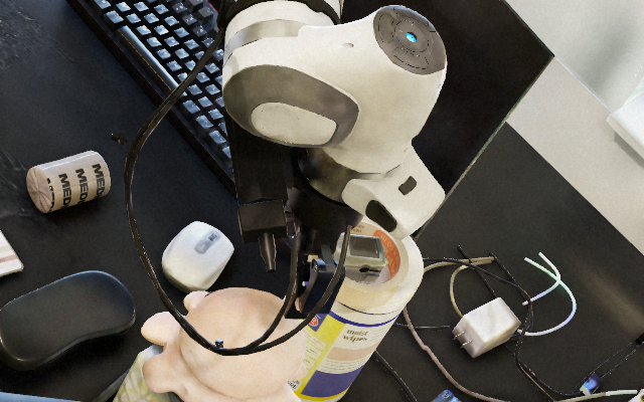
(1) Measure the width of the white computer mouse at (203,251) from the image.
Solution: 6 centimetres
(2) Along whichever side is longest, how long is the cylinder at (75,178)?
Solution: 9 centimetres
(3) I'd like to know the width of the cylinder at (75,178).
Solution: 5 centimetres
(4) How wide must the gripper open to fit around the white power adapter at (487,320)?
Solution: 7 centimetres
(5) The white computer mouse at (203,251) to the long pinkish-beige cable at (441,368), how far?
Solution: 29 centimetres
